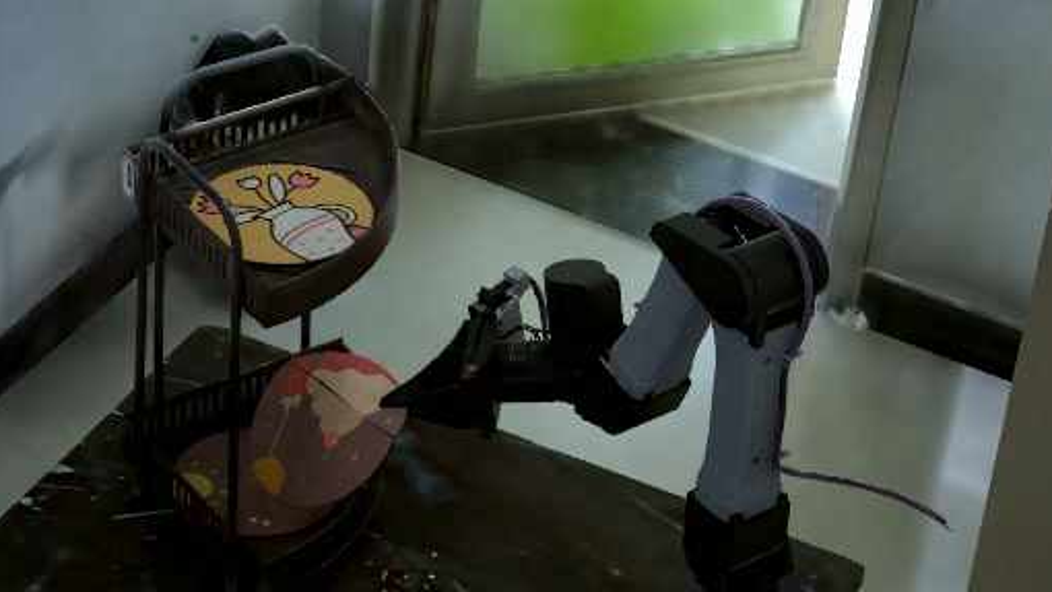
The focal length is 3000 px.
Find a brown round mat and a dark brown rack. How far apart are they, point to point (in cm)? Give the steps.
Brown round mat: pixel (337, 446), depth ≈ 271.2 cm
Dark brown rack: pixel (279, 566), depth ≈ 262.8 cm
Gap across the image ≈ 10.6 cm
Depth gap = 271.2 - 262.8 = 8.4 cm
Total distance = √(gap across the image² + depth gap²) = √(10.6² + 8.4²) = 13.5 cm
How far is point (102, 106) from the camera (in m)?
3.99
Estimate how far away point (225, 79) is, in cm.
422.4
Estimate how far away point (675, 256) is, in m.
2.50
